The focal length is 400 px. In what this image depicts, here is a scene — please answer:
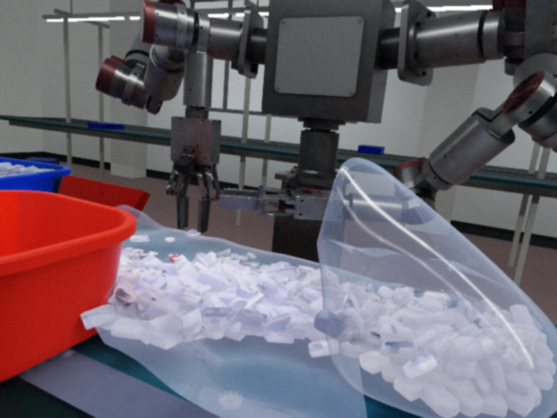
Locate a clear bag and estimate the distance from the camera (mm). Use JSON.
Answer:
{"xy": [389, 248], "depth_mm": 392}

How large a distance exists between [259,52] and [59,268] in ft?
2.711

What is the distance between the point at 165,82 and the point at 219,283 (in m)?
0.458

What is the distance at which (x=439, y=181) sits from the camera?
67.1 centimetres

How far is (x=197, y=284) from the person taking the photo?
1.658ft

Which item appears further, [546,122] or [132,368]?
[546,122]

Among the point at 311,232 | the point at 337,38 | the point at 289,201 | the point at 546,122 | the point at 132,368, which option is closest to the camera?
the point at 132,368

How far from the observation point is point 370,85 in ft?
2.935

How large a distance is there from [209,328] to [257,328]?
0.053m

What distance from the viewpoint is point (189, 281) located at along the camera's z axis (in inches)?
19.80

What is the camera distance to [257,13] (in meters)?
1.040

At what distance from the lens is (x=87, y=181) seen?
56.05 inches

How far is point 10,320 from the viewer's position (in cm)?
33.6

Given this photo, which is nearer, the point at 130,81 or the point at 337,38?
the point at 130,81

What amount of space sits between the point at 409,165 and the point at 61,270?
0.605 m

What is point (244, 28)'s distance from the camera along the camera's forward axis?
98.6 centimetres

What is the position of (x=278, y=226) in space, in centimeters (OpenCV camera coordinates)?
(0.1, 4.7, 104.9)

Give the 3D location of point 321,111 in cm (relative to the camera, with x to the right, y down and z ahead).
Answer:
(10.2, -23.3, 95.2)
